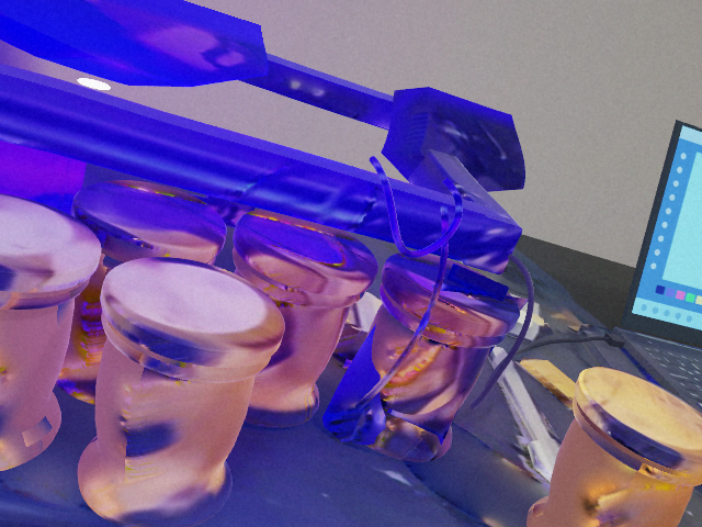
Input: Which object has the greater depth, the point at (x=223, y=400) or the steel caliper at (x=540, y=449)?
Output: the steel caliper at (x=540, y=449)
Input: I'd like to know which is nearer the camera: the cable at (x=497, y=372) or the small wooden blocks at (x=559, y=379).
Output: the cable
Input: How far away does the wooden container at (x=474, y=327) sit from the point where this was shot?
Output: about 51.9 cm
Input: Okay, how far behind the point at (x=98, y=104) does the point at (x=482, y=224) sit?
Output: about 7.7 cm
